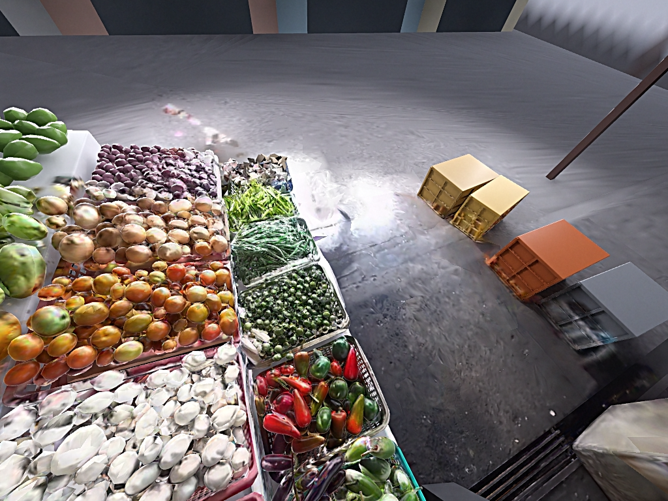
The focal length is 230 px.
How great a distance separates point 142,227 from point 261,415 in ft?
2.207

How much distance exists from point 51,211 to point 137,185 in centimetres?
25.6

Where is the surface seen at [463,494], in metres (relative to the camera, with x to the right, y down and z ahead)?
(0.461, 0.867, 0.806)

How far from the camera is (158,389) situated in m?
0.526

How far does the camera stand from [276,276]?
0.918m

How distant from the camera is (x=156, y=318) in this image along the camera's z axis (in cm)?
61.5

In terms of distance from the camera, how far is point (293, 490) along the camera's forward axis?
54.5cm

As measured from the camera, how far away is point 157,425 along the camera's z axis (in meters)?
0.489

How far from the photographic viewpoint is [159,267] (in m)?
0.684

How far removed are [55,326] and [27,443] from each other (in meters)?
0.215

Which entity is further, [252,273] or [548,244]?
[548,244]

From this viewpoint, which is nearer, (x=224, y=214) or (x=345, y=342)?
(x=345, y=342)

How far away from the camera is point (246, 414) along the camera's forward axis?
1.818ft

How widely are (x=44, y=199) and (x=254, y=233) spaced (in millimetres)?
603

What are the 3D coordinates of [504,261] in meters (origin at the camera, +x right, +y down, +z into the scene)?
(1.103, 0.070, 1.465)

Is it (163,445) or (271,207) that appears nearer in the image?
(163,445)

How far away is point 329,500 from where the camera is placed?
526 millimetres

